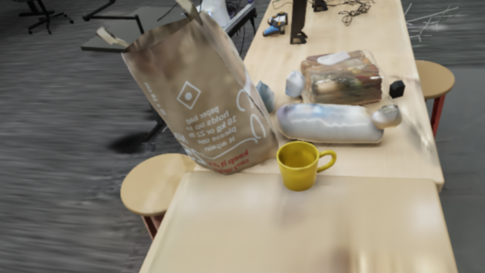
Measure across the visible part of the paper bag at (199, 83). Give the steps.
Physical size: about 38.3 cm
Endpoints: (156, 27), (260, 163)
Apparent size = sqrt((260 - 156)^2 + (163 - 27)^2) = 171 px
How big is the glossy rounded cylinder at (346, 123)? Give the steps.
Physical size: about 29.7 cm
Endpoints: (276, 122), (398, 124)
Apparent size = sqrt((398 - 276)^2 + (124 - 122)^2) = 122 px
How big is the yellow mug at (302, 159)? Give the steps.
Physical size: about 10.7 cm
Endpoints: (282, 181), (315, 147)
Apparent size = sqrt((315 - 282)^2 + (181 - 147)^2) = 47 px
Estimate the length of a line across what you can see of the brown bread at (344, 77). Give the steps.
Physical size: about 28.0 cm
Endpoints: (285, 82), (386, 75)
Apparent size = sqrt((386 - 285)^2 + (82 - 75)^2) = 101 px
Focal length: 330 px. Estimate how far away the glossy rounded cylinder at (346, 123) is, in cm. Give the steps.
Depth = focal length * physical size / apparent size = 330 * 29.7 / 122 = 80.3 cm
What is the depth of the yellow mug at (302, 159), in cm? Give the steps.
Depth = focal length * physical size / apparent size = 330 * 10.7 / 47 = 75.1 cm
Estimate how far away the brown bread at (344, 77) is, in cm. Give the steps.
Depth = focal length * physical size / apparent size = 330 * 28.0 / 101 = 91.5 cm
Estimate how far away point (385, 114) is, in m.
0.757
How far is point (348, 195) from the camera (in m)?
0.735
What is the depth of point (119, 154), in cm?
255.9
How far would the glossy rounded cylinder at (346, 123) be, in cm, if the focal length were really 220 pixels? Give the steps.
Depth = focal length * physical size / apparent size = 220 * 29.7 / 122 = 53.6 cm
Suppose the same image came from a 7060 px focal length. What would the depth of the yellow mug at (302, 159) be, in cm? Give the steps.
Depth = focal length * physical size / apparent size = 7060 * 10.7 / 47 = 1607.3 cm
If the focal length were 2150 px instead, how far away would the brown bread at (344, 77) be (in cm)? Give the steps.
Depth = focal length * physical size / apparent size = 2150 * 28.0 / 101 = 596.0 cm
